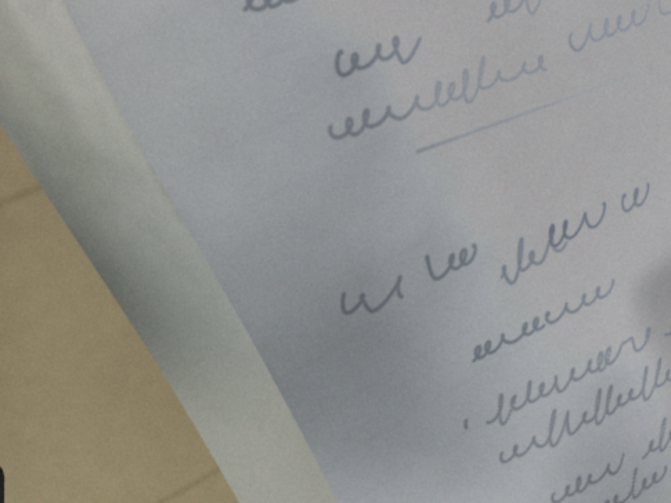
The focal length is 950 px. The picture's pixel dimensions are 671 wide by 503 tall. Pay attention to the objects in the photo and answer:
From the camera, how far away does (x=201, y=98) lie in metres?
0.113

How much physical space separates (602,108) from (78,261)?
2.433 ft

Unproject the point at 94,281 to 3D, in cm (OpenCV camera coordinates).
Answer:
(-21.1, 2.6, 84.3)

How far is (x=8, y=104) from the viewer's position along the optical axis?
0.368 ft

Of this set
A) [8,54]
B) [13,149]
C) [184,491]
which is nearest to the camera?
[8,54]

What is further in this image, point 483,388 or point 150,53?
point 483,388

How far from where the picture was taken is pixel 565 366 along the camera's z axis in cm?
14.9

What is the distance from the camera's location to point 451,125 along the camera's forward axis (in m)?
0.128

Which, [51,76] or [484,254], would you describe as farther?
[484,254]

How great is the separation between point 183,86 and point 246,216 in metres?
0.018

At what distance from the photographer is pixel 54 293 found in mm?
829

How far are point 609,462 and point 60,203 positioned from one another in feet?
0.322

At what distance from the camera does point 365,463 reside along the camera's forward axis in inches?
5.44

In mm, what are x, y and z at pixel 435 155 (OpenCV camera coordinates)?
(14, -13, 128)

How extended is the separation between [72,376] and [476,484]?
2.473 feet

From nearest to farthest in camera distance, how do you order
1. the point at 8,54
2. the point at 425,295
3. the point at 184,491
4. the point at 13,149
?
the point at 8,54 → the point at 425,295 → the point at 13,149 → the point at 184,491

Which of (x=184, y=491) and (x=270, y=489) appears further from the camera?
(x=184, y=491)

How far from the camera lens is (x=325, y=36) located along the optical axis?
117mm

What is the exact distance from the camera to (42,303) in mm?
825

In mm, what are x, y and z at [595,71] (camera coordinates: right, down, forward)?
(38, -26, 136)

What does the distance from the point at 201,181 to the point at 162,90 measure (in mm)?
12

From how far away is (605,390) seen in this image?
0.504ft

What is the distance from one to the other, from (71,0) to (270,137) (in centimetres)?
2.8
